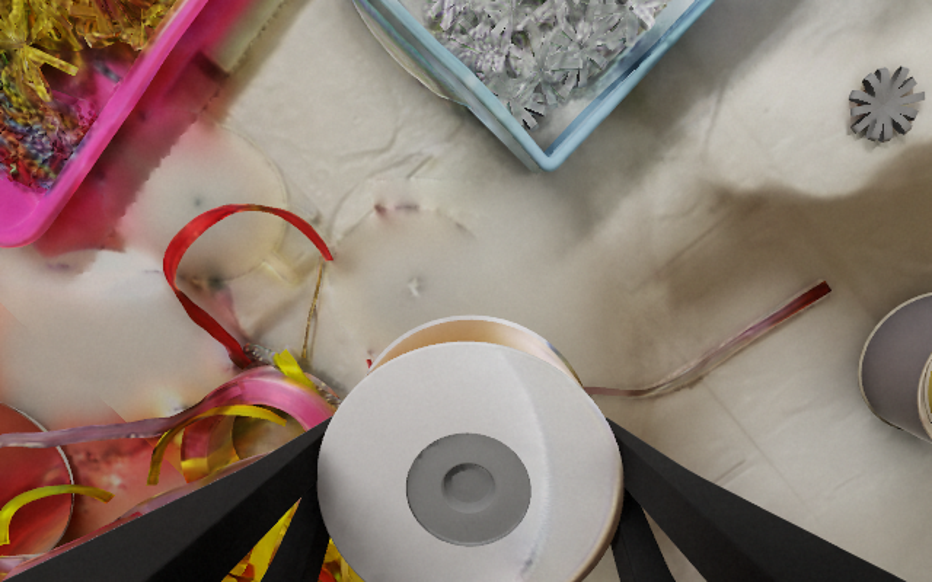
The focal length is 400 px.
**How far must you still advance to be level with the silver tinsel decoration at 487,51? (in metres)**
0.091 metres

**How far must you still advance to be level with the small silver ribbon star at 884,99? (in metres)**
0.100 metres

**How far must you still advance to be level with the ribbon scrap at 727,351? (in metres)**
0.077 metres

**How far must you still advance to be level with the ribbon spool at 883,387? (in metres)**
0.065 metres

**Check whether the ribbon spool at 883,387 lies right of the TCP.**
yes

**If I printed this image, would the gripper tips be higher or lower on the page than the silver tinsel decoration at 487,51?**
lower

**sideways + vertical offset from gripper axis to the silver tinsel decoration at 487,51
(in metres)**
right: 0.005 metres and up: 0.108 metres

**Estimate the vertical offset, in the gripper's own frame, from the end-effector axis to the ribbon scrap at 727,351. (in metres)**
down: 0.017 metres

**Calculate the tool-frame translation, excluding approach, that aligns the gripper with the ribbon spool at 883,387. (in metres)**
right: 0.182 metres and down: 0.027 metres

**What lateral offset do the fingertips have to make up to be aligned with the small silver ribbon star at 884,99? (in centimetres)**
right: 17.1 centimetres

